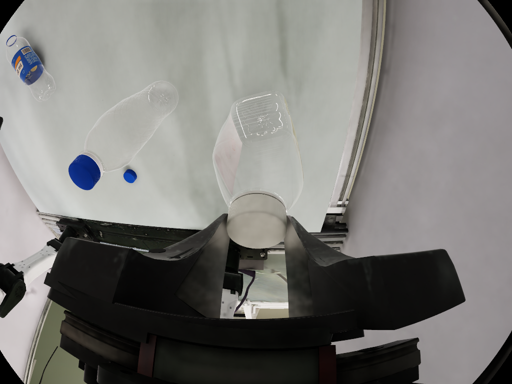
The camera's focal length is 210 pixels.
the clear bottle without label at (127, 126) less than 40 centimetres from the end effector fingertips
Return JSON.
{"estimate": true}
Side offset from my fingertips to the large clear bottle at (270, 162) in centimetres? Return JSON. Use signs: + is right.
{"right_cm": 0.9}
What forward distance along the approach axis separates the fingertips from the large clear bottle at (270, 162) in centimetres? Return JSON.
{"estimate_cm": 3.3}
